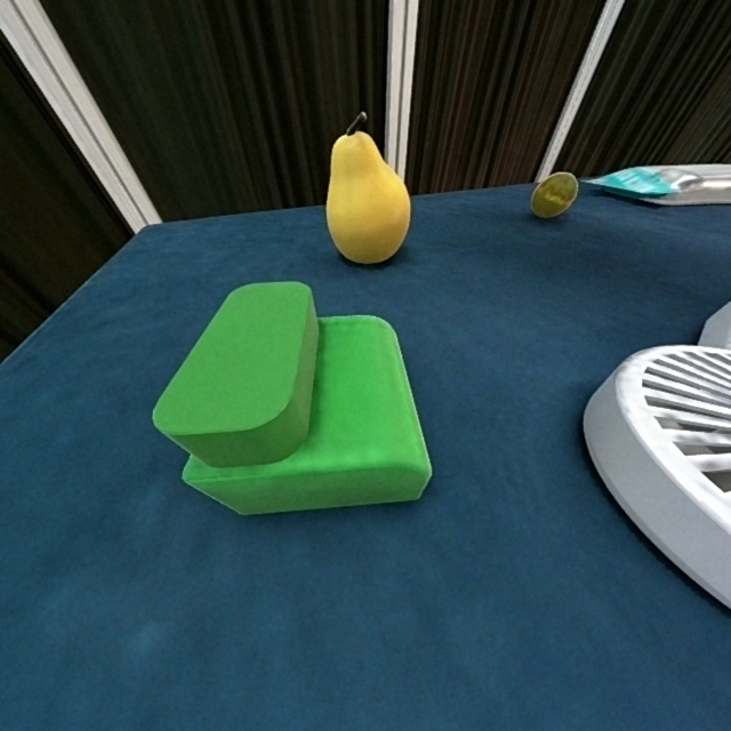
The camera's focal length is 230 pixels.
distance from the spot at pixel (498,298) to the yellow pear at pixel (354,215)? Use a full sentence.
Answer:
The Euclidean distance from the spot at pixel (498,298) to the yellow pear at pixel (354,215) measures 5.0 in.
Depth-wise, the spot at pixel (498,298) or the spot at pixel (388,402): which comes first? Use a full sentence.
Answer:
Depth-wise, of the spot at pixel (498,298) and the spot at pixel (388,402), the nearer is the spot at pixel (388,402).
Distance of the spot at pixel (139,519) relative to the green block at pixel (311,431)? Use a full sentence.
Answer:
A straight line from the green block at pixel (311,431) to the spot at pixel (139,519) would be 2.9 in long.
